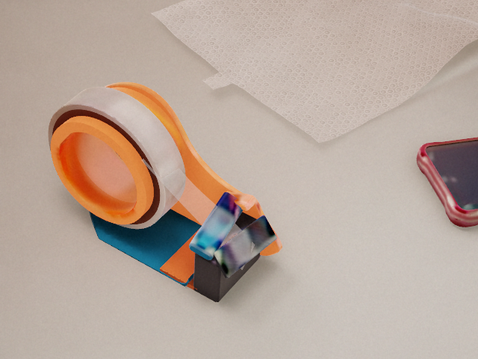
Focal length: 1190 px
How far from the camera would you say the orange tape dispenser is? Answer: The depth is 78.9 cm.
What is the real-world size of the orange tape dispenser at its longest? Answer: Roughly 15.5 cm at its longest.
